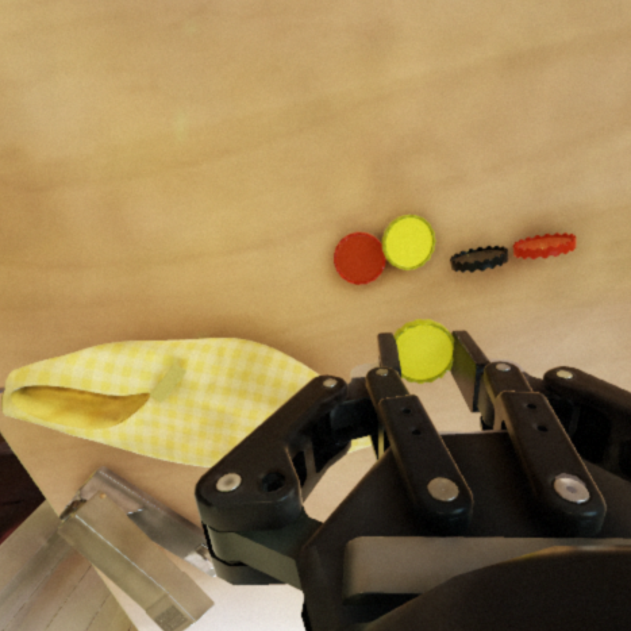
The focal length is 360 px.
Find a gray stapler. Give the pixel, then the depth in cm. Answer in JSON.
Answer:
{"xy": [131, 516], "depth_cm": 31.3}

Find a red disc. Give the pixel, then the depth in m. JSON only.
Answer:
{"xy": [364, 247], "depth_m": 0.214}

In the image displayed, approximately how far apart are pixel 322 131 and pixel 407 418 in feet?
0.553

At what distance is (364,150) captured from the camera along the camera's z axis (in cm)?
20.0

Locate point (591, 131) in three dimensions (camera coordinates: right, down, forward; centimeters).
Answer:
(15.0, -9.9, 18.0)

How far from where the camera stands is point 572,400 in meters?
0.105

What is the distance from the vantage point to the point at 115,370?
21.3 cm

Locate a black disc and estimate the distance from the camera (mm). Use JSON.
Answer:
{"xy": [491, 253], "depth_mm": 195}

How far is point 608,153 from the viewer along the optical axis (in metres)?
0.182

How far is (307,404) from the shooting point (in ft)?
0.358

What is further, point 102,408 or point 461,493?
point 102,408

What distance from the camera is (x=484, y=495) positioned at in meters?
0.072

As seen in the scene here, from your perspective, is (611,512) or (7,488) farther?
(7,488)

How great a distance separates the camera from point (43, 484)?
32.0 centimetres

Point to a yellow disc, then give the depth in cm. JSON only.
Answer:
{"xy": [434, 354], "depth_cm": 16.2}

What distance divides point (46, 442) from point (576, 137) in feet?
1.363

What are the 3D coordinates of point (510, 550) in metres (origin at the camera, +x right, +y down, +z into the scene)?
(0.034, 0.041, 0.057)

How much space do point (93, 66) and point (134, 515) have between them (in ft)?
1.029

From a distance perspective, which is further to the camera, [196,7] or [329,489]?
[329,489]

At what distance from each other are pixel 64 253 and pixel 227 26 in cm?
16.2

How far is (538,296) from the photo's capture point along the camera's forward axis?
0.213m
